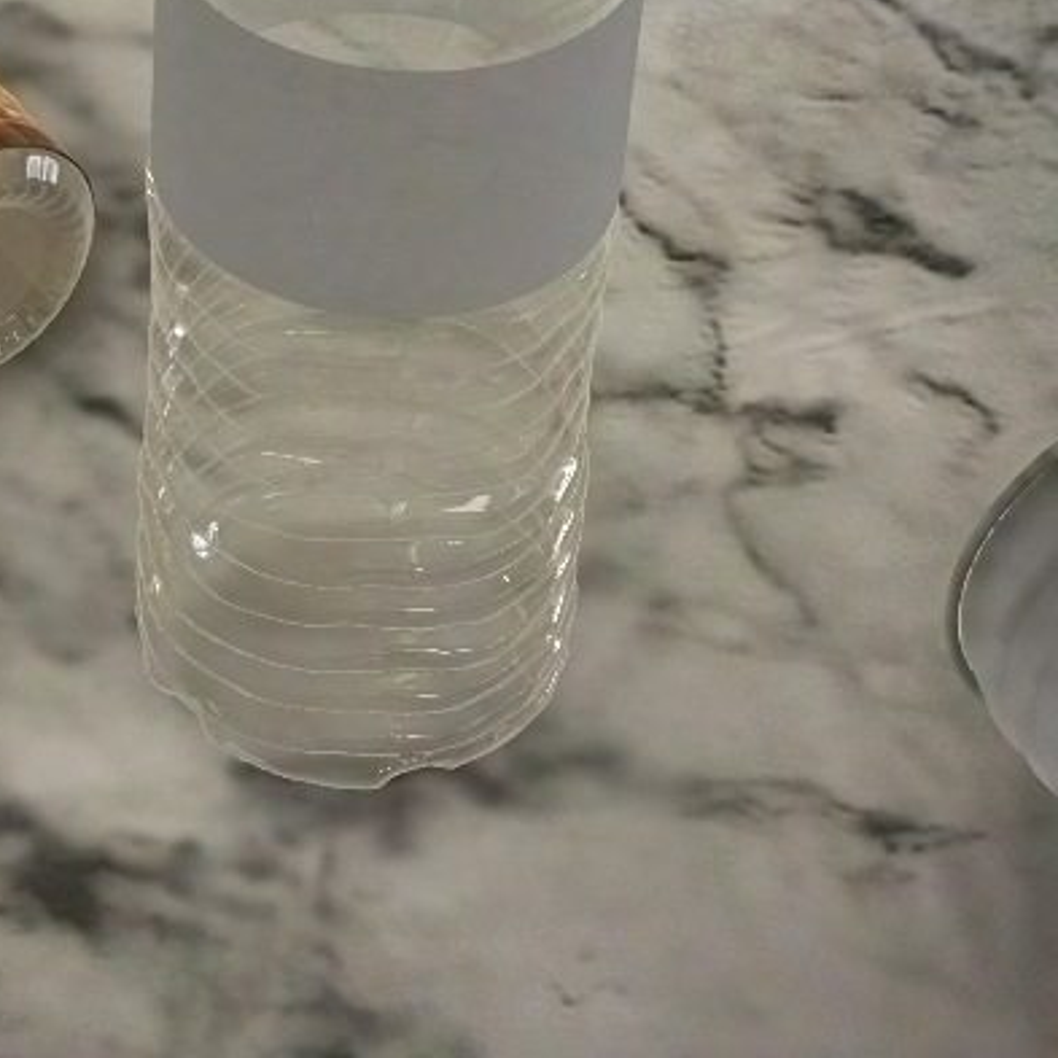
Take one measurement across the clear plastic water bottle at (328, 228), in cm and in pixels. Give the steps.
Physical size ~ 6.1 cm
Endpoints: (148, 222), (613, 239)
Size in pixels = sqrt((613 - 148)**2 + (239 - 222)**2) = 465 px
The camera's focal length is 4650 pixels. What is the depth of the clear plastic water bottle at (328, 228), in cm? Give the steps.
Depth = focal length * physical size / size in pixels = 4650 * 6.1 / 465 = 61.0 cm
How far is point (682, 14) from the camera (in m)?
0.800
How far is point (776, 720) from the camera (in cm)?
67.9
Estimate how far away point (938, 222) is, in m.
0.763
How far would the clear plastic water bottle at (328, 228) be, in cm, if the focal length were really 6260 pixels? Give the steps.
Depth = focal length * physical size / size in pixels = 6260 * 6.1 / 465 = 82.1 cm
